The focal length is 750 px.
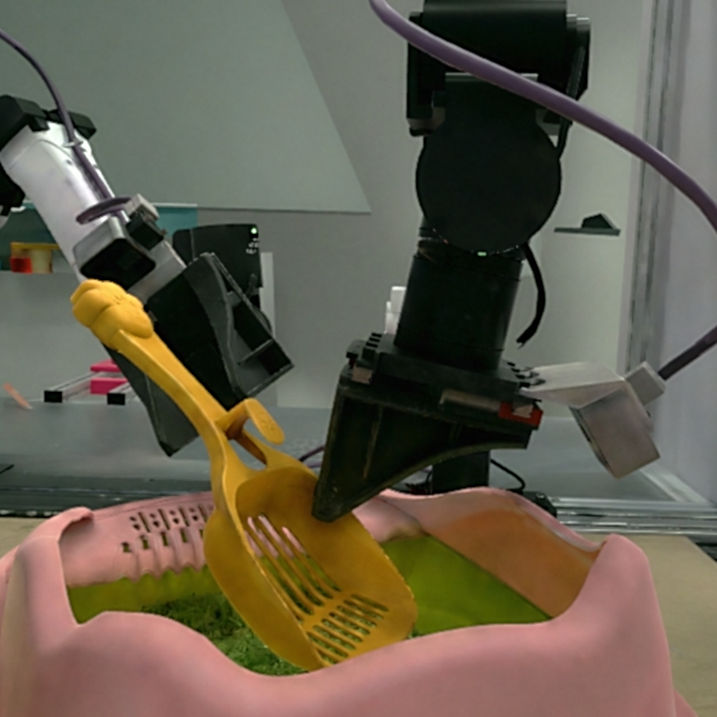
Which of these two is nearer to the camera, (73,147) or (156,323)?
(156,323)

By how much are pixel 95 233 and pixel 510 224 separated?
34.7cm

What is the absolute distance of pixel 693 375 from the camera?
91.3cm

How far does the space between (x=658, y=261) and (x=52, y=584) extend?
919mm

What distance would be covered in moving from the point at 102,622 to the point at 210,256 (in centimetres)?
33.4

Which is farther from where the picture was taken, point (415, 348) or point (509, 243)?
point (415, 348)

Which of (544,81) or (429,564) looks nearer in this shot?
(544,81)

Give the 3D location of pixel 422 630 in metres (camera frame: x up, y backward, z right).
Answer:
(-0.187, -0.523, 0.044)

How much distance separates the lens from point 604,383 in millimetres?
353

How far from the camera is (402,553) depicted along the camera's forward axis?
1.801 ft

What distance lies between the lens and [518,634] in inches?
9.89

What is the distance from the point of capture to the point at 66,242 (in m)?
0.663

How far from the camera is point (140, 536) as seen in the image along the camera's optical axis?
48.6cm

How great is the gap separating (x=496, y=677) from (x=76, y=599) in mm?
351

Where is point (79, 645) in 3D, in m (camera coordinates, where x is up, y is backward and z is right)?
(-0.083, -0.223, -0.081)

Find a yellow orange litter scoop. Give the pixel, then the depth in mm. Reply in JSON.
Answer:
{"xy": [371, 580], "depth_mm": 401}

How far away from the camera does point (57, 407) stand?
1.235m

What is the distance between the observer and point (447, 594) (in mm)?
498
